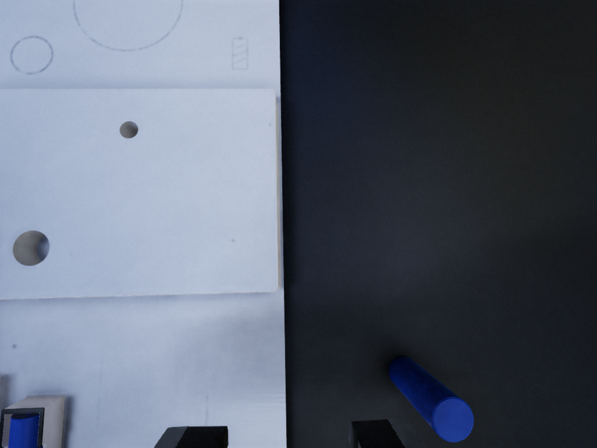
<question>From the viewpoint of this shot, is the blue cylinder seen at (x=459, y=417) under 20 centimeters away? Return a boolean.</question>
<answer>True</answer>
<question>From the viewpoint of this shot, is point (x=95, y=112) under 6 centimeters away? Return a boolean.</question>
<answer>False</answer>
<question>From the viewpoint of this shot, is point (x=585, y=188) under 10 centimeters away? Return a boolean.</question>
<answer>False</answer>
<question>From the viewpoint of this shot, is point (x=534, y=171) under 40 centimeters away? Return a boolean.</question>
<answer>True</answer>
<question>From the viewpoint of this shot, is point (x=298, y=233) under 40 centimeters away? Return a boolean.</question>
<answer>True</answer>
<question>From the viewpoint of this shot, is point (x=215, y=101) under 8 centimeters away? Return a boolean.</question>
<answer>False</answer>
